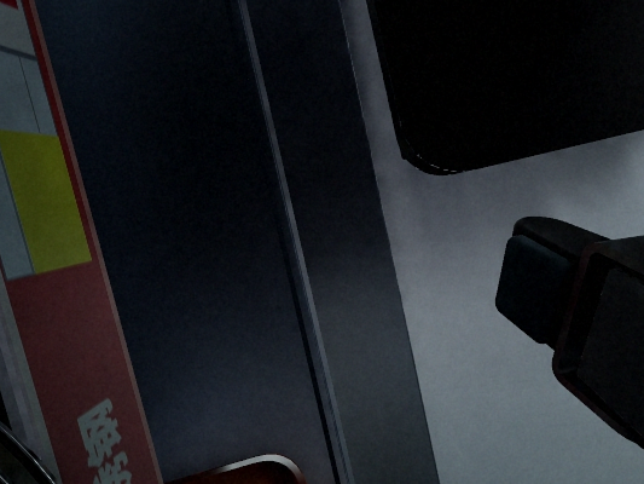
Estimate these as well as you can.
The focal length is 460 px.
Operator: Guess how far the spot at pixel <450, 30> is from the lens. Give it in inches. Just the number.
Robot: 22.4
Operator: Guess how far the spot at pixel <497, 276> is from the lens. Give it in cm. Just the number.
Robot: 97.3
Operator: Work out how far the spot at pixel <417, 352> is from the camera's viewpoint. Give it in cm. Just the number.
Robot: 101.5
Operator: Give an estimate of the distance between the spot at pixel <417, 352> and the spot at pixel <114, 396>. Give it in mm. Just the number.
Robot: 937
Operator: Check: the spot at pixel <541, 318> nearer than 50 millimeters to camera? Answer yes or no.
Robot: No
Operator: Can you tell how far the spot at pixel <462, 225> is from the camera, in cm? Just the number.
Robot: 97.1
